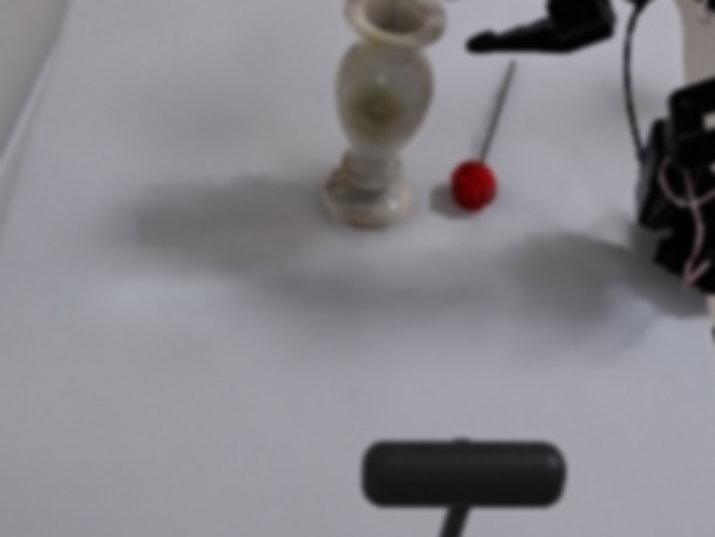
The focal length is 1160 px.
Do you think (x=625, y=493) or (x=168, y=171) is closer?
(x=625, y=493)

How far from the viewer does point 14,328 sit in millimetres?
849

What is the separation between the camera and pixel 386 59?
0.809 meters

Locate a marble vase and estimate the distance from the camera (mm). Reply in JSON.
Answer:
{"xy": [400, 65], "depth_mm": 814}

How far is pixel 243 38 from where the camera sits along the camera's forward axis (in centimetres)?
107.1

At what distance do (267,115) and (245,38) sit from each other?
0.104 m

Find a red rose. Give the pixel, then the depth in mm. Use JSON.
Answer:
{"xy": [479, 179], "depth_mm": 941}

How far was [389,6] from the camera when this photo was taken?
0.824m

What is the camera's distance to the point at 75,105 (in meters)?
0.996

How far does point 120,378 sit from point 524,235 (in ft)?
1.124

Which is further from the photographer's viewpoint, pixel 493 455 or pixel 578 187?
pixel 578 187

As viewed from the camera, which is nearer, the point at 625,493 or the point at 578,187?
the point at 625,493

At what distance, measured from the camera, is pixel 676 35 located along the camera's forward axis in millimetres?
1134

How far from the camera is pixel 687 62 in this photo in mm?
2334

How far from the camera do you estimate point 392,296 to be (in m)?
0.896

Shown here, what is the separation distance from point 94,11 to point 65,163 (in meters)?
0.195

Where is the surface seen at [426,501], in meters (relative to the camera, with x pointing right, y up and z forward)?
(0.030, -0.099, 0.504)

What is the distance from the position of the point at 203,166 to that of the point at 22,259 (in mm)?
165

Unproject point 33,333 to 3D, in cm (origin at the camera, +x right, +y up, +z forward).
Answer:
(-23.2, -4.6, 84.7)
